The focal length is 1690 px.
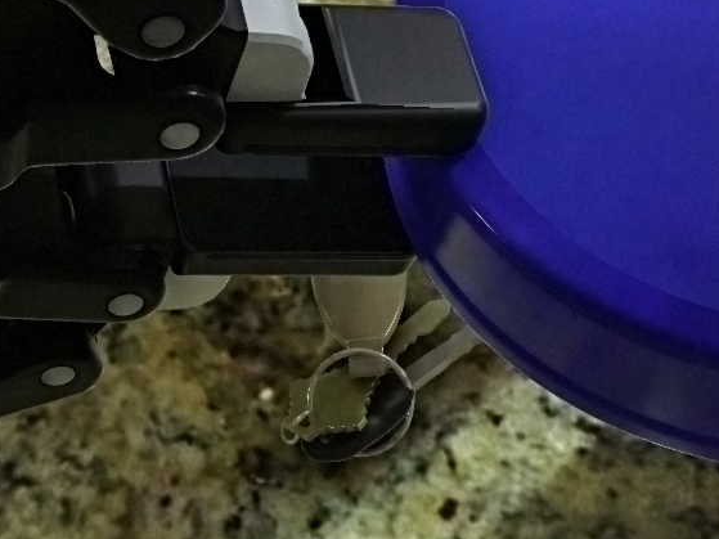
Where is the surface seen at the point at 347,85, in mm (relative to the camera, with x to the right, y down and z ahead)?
(-1, -24, 218)

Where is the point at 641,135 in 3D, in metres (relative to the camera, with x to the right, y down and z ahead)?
(0.038, -0.018, 0.229)

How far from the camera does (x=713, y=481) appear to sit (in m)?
0.42

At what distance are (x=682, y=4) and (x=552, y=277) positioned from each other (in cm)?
5.2

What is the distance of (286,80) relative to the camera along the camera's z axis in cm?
21.1

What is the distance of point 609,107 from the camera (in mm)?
232

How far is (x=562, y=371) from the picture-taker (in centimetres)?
22.8

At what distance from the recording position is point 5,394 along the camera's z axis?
24.4 centimetres

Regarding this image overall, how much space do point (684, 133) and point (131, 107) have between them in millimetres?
77

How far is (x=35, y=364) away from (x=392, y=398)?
0.20 metres

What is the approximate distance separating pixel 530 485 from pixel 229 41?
24.5 centimetres

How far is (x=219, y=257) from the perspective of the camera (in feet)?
0.77

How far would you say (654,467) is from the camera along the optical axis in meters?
0.43

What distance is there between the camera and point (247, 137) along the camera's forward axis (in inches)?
8.41

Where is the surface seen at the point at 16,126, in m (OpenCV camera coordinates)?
(-0.040, -0.017, 0.194)

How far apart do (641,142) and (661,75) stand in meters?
0.01

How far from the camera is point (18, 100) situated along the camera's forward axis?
0.642ft
